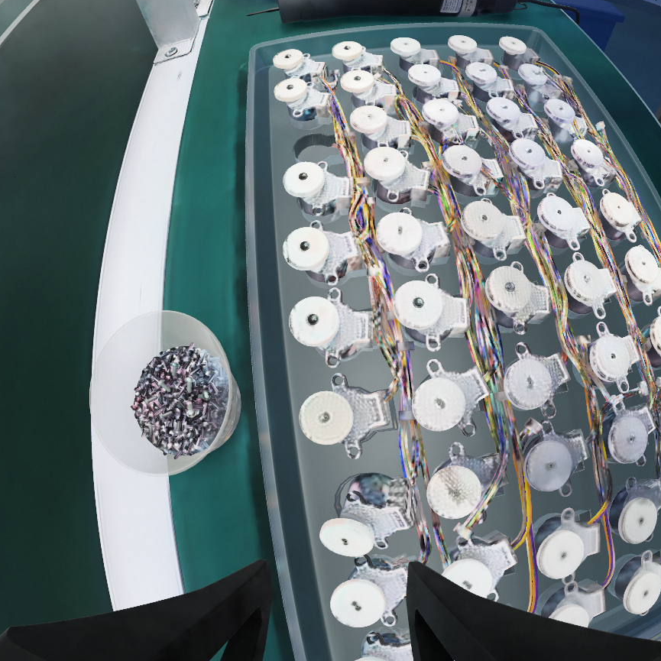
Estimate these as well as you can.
the stepper motor at pixel [363, 602] distance from the aluminium rail at pixel [147, 147] - 321 mm
the white component at pixel [426, 241] z-depth - 184 mm
shallower of the stepper motor at pixel [363, 602] and the aluminium rail at pixel [147, 147] - the stepper motor
depth at the spot at pixel [46, 537] - 184 mm
